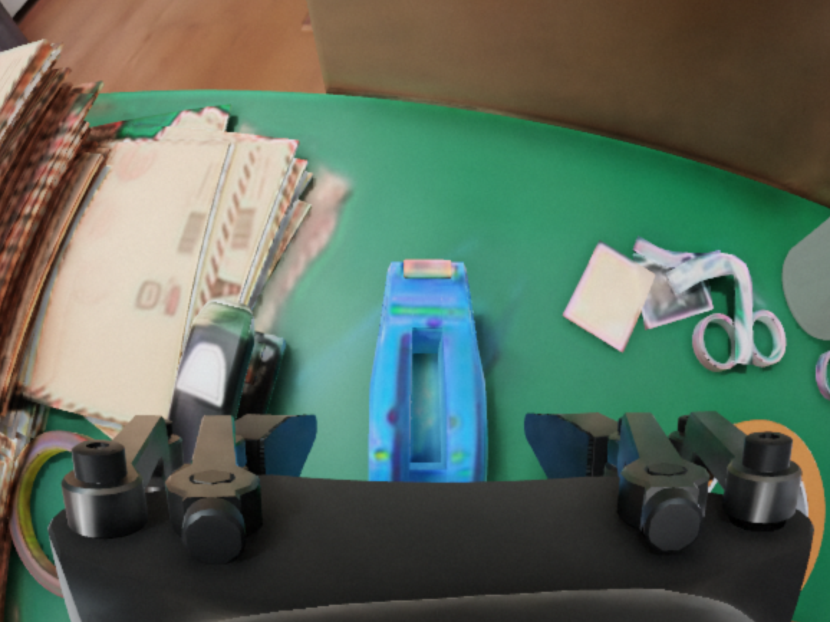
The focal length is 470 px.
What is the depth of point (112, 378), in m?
0.217
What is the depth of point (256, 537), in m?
0.045
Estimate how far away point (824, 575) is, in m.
0.186
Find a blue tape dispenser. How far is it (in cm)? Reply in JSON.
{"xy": [427, 425], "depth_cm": 21.7}
